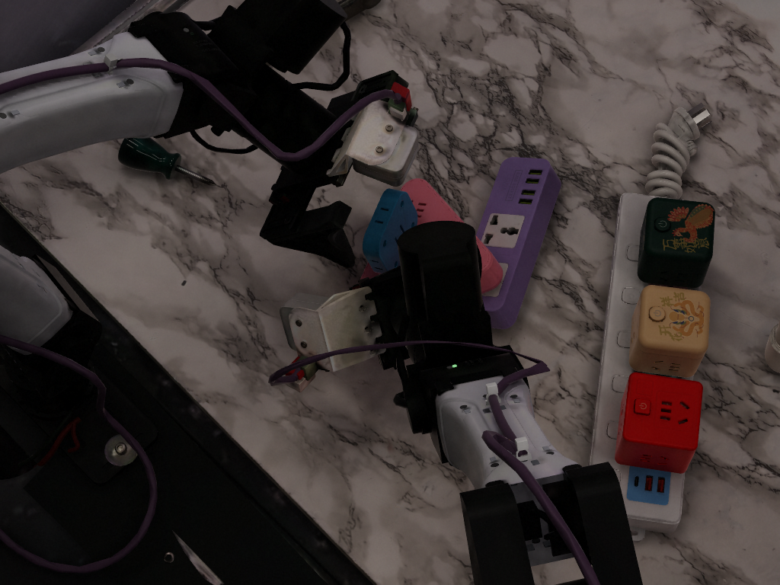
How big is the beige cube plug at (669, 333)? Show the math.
Actual size ≈ 7.6 cm
Edge pixels: (664, 374), (675, 288)
Size in pixels = √((675 − 664)² + (374 − 288)²) = 87 px
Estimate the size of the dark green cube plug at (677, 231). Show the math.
Actual size ≈ 7.6 cm
Edge pixels: (672, 285), (681, 199)
Size in pixels = √((681 − 672)² + (285 − 199)²) = 86 px
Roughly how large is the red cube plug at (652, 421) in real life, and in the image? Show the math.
Actual size ≈ 6.8 cm
Edge pixels: (619, 417), (699, 428)
Size in pixels = √((699 − 619)² + (428 − 417)²) = 81 px
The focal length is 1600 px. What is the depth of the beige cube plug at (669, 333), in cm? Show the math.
Distance = focal length × actual size ÷ size in pixels = 1600 × 7.6 ÷ 87 = 139.8 cm
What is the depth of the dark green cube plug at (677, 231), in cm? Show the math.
Distance = focal length × actual size ÷ size in pixels = 1600 × 7.6 ÷ 86 = 141.4 cm
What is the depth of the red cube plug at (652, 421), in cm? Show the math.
Distance = focal length × actual size ÷ size in pixels = 1600 × 6.8 ÷ 81 = 134.3 cm
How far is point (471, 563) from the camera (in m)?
0.940
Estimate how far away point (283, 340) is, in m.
1.410
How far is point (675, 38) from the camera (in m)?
1.539
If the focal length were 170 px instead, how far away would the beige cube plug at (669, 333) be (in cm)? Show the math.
Distance = focal length × actual size ÷ size in pixels = 170 × 7.6 ÷ 87 = 14.9 cm
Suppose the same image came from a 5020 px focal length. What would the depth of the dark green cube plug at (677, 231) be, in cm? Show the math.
Distance = focal length × actual size ÷ size in pixels = 5020 × 7.6 ÷ 86 = 443.6 cm
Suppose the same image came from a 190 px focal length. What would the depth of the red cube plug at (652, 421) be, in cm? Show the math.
Distance = focal length × actual size ÷ size in pixels = 190 × 6.8 ÷ 81 = 16.0 cm
